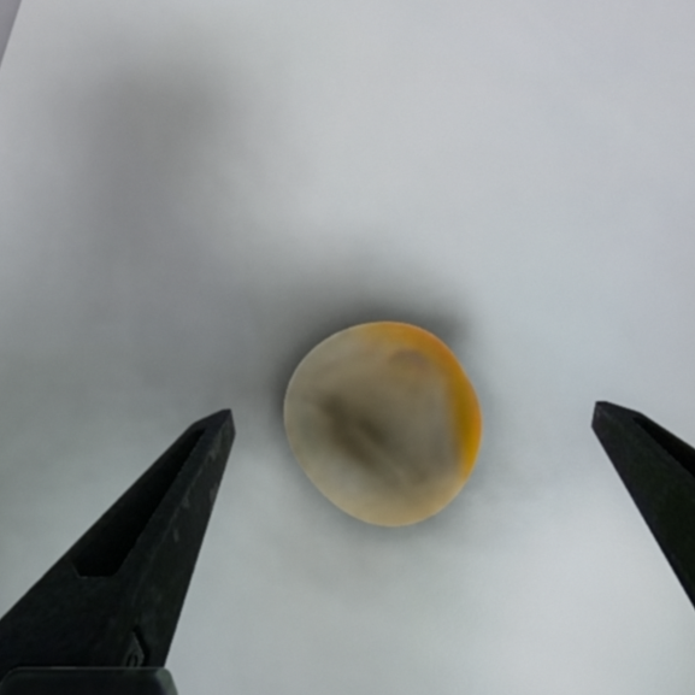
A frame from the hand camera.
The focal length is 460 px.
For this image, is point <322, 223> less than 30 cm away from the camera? yes
